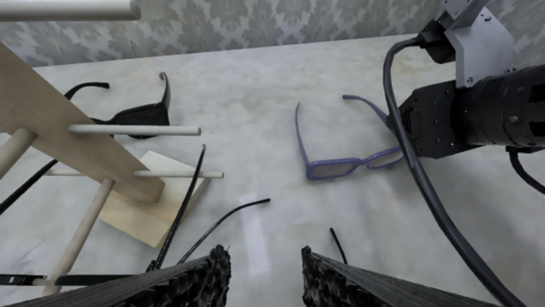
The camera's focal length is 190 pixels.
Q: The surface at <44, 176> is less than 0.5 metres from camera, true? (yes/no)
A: Yes
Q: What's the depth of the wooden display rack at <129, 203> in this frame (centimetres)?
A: In camera coordinates, the wooden display rack at <129, 203> has a depth of 21 centimetres.
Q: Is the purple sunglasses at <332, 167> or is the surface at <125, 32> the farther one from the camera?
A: Of the purple sunglasses at <332, 167> and the surface at <125, 32>, the one with the larger depth is the surface at <125, 32>.
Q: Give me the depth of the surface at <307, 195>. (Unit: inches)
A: The depth of the surface at <307, 195> is 9 inches.
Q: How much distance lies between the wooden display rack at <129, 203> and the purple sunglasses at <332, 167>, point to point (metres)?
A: A string stretched from the wooden display rack at <129, 203> to the purple sunglasses at <332, 167> would measure 0.23 metres.
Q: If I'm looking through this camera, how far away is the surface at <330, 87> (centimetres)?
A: Seen from the camera, the surface at <330, 87> lies at a depth of 35 centimetres.
